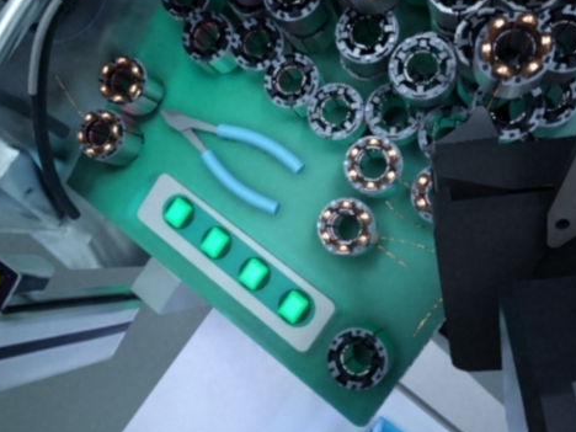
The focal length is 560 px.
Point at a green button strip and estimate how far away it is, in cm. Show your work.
Position in the image: (223, 266)
Edge pixels: (147, 195), (322, 330)
Span in the image = √((322 - 147)² + (330 - 195)²) = 221 px
Actual span ≈ 16.0 cm
Depth = focal length · actual span / span in the image = 560 · 16.0 / 221 = 40.5 cm
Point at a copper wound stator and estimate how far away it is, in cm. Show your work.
Position in the image: (369, 236)
Edge pixels: (360, 254), (368, 206)
Span in the image = √((368 - 360)² + (254 - 206)²) = 49 px
Actual span ≈ 3.0 cm
Depth = focal length · actual span / span in the image = 560 · 3.0 / 49 = 34.3 cm
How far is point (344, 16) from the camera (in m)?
0.333
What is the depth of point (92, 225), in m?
0.441
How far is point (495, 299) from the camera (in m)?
0.158
